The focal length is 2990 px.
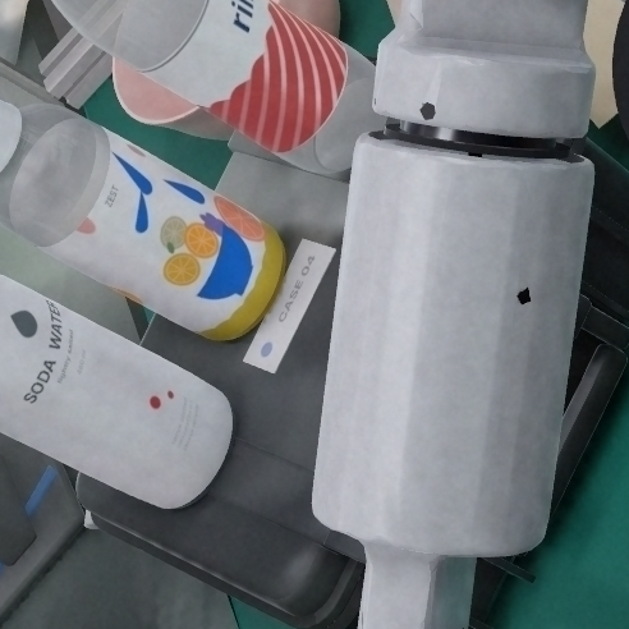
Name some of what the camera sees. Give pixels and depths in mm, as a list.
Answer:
- clear plastic bottle (308,123): 1425 mm

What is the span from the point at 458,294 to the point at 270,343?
578 millimetres

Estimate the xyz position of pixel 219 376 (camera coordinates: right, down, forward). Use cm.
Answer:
(-4.7, 3.0, 147.1)

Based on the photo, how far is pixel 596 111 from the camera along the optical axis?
1458mm

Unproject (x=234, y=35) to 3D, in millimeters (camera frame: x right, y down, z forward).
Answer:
(-37, -129, 1387)

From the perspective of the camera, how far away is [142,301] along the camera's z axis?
1.441 metres

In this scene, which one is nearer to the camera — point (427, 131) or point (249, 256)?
point (427, 131)

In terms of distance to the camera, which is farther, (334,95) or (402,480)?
(334,95)

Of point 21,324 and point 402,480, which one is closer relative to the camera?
point 402,480

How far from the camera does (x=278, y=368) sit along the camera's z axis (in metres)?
1.440

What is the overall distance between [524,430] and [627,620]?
1.664 ft

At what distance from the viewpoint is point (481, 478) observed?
0.887m

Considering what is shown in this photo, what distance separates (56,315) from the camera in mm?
1377

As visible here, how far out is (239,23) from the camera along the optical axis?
1388 mm

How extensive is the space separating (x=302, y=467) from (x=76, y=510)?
34.9cm

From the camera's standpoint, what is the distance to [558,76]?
87.8 cm

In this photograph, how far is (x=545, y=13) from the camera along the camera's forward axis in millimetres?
896

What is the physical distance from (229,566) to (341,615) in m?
0.064
